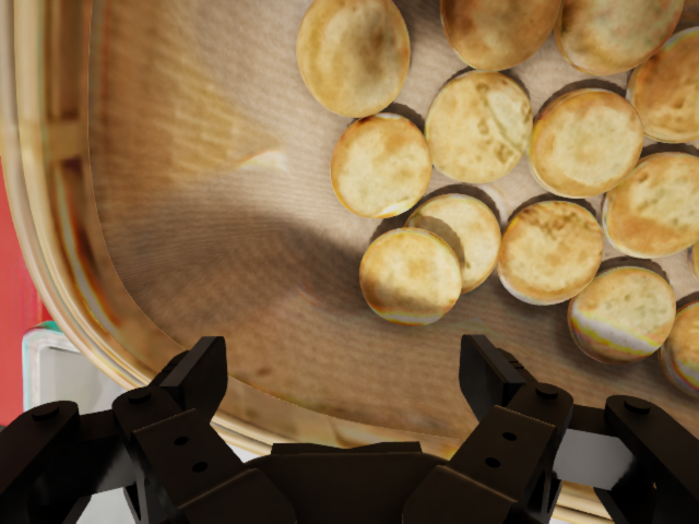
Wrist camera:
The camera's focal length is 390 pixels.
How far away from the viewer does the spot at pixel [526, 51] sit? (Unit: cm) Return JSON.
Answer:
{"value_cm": 32.7}
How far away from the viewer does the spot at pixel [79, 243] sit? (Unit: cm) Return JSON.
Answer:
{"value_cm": 20.2}
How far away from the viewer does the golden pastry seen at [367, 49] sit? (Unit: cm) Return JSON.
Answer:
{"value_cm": 30.6}
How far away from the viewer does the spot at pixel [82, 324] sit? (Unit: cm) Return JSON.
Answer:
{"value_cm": 20.5}
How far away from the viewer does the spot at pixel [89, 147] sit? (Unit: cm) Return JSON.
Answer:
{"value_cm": 20.3}
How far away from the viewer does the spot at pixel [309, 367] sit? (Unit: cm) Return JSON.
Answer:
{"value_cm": 31.6}
